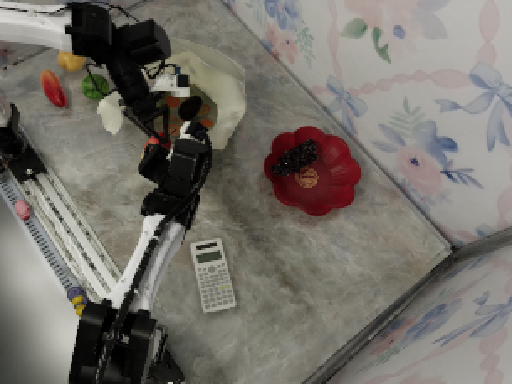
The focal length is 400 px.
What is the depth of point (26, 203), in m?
0.968
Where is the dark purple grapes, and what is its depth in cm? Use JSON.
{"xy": [291, 163], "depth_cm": 99.4}
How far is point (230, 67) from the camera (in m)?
1.060
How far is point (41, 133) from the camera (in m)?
1.067
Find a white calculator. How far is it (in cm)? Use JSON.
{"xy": [222, 292], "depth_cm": 93.4}
